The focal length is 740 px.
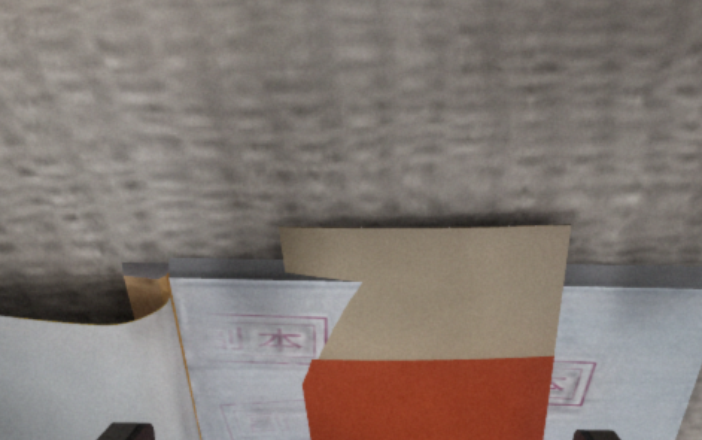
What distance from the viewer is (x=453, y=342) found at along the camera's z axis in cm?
18.0

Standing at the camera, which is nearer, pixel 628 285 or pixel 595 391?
pixel 628 285

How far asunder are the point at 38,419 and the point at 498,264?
12.4 cm

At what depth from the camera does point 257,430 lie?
0.204m

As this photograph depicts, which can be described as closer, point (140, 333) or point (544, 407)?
point (140, 333)

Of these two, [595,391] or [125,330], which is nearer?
[125,330]

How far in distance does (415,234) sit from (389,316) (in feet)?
0.082

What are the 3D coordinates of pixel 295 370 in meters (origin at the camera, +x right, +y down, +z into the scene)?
(-0.014, 0.038, 0.190)

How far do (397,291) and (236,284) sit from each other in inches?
1.47

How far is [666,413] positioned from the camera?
194mm

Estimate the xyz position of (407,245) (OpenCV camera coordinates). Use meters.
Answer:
(0.013, 0.006, 0.164)

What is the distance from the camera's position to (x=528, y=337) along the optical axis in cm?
17.8

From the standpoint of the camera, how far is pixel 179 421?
0.639ft

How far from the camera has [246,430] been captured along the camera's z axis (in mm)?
205

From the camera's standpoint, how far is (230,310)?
7.02 inches

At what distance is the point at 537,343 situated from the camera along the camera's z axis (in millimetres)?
179

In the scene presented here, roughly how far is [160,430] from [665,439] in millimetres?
136

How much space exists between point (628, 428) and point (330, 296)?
9.3 cm

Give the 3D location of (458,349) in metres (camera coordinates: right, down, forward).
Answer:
(0.026, 0.032, 0.181)

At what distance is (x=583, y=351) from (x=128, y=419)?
11.5cm

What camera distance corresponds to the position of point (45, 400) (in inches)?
7.43
